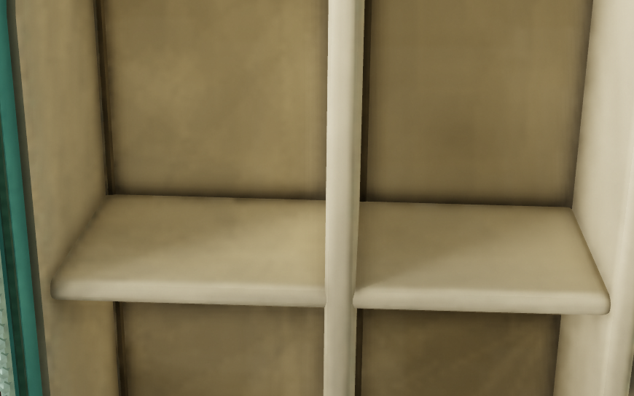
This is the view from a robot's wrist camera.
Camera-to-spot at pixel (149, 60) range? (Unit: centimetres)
12.1 cm, roughly.
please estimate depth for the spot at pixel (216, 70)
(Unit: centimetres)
It's about 12.1 cm away.
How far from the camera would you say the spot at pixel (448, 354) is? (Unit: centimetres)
It's about 13.3 cm away.
